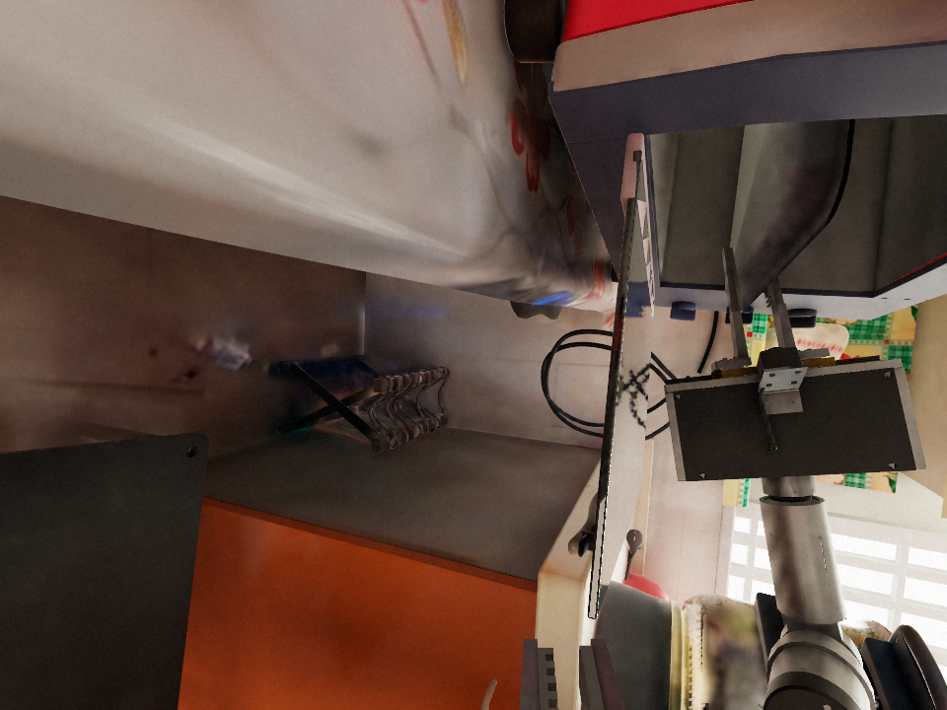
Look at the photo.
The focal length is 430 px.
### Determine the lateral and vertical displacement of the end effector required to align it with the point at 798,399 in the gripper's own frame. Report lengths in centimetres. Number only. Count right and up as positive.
[19.3, 2.1]

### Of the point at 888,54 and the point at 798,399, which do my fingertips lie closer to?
point at 888,54

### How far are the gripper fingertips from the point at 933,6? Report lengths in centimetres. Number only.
23.6

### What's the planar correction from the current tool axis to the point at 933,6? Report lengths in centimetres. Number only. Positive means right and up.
[12.7, 19.0]

